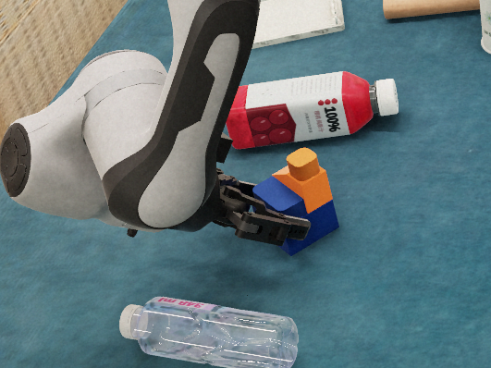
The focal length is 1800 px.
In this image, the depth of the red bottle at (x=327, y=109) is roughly 2.01 m.
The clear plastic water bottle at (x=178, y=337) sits 1.75 m from the camera.
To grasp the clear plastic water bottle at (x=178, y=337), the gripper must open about 0.06 m.
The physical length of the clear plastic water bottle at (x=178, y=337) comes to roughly 0.17 m.
